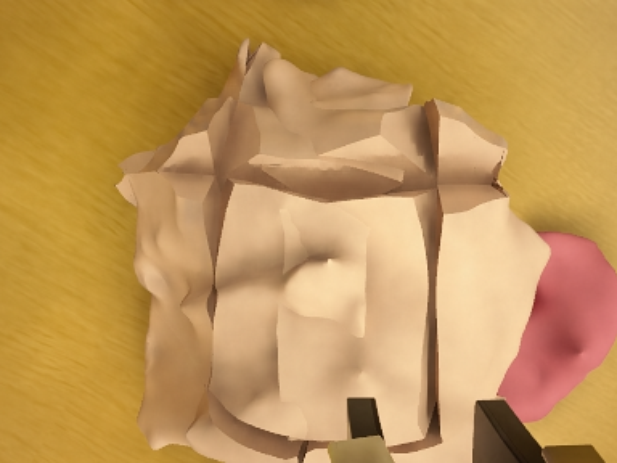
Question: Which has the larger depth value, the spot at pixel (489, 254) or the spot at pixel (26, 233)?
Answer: The spot at pixel (26, 233).

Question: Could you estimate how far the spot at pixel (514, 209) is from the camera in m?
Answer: Approximately 0.355 m.

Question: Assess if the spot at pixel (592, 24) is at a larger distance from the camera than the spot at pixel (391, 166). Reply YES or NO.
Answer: YES.

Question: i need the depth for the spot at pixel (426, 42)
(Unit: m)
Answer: Approximately 0.338 m.

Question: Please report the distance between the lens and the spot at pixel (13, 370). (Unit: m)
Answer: Approximately 0.369 m.

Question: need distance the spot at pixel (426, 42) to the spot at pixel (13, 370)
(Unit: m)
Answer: Approximately 0.269 m.

